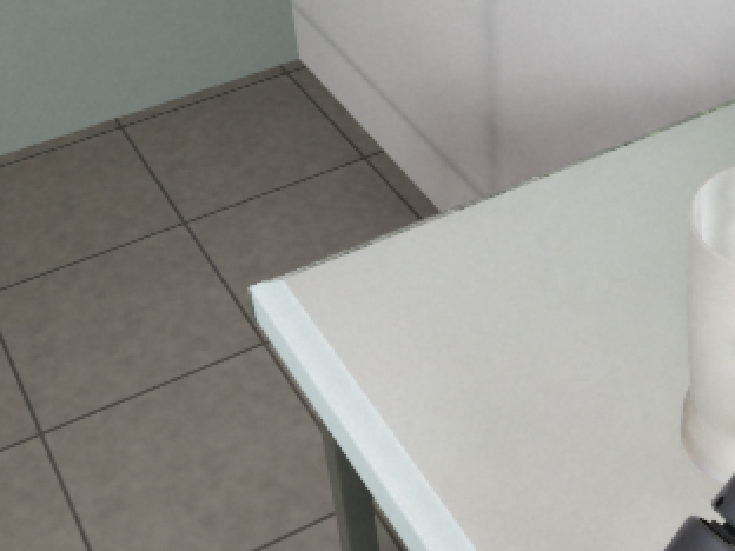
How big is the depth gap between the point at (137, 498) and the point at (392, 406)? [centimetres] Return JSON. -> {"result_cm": 107}
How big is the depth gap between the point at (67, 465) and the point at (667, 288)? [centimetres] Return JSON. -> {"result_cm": 106}
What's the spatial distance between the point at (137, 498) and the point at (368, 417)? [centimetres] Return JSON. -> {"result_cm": 118}
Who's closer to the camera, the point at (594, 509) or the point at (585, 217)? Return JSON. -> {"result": "point at (594, 509)"}
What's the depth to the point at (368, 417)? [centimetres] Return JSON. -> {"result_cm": 103}
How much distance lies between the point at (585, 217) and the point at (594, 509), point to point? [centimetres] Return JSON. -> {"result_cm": 37}
